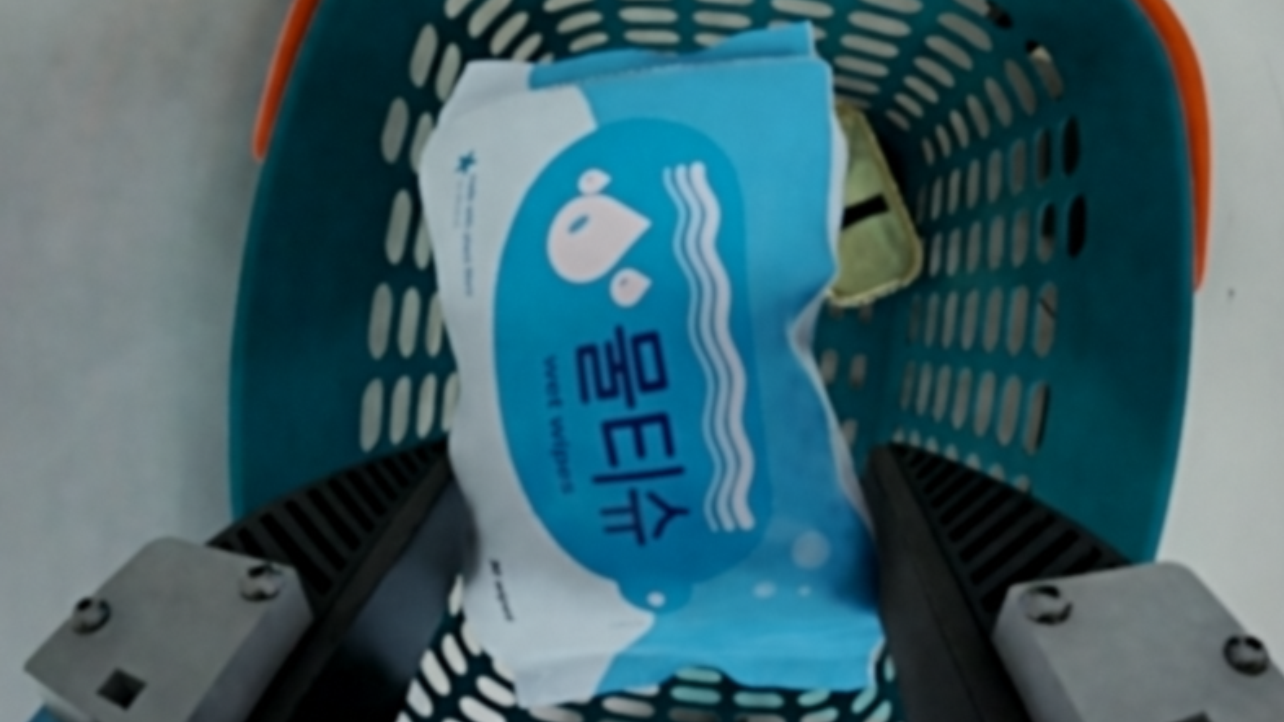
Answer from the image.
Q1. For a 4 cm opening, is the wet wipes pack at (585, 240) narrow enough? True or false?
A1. false

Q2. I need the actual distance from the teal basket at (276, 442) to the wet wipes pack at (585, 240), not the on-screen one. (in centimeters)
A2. about 12.9 cm

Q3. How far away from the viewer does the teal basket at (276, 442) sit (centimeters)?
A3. about 14.2 cm

